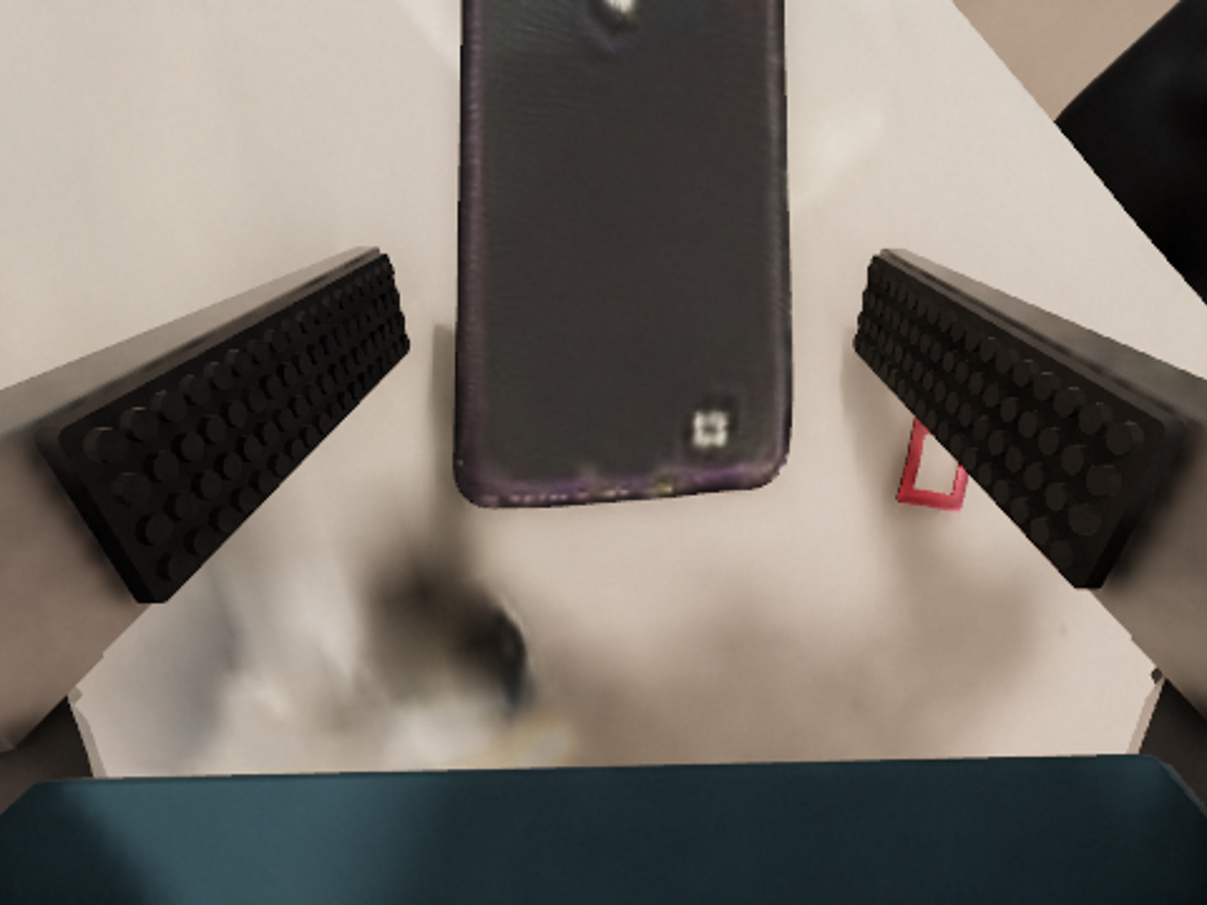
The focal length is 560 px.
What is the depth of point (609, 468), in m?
0.139
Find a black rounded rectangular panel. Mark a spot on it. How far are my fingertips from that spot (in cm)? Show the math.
Where the fingertips would meet: pixel (634, 281), depth ≈ 13.0 cm
Black rounded rectangular panel: pixel (672, 393), depth ≈ 14.0 cm
Forward = object depth − fingertip depth = 14.0 − 13.0 = 1.0 cm
Right of the fingertips ≈ 0.9 cm
Down from the fingertips ≈ 2.4 cm
Distance = √(forward² + right² + down²) = √(1.0² + 0.9² + 2.4²) = 2.8 cm
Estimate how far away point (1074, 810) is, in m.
0.021
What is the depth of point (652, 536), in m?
0.140
